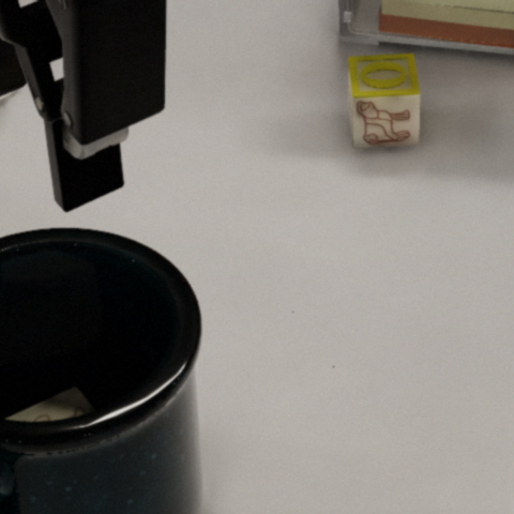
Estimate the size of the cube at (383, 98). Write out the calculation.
Physical size ≈ 4.1 cm
Endpoints: (381, 54), (386, 146)
Size in pixels = sqrt((386 - 381)^2 + (146 - 54)^2) = 92 px
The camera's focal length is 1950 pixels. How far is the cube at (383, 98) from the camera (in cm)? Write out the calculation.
Distance = focal length * physical size / size in pixels = 1950 * 4.1 / 92 = 86.9 cm
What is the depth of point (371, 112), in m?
0.84
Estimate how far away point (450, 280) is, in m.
0.79
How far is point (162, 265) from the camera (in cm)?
67.3
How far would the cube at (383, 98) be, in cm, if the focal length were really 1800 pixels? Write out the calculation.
Distance = focal length * physical size / size in pixels = 1800 * 4.1 / 92 = 80.2 cm
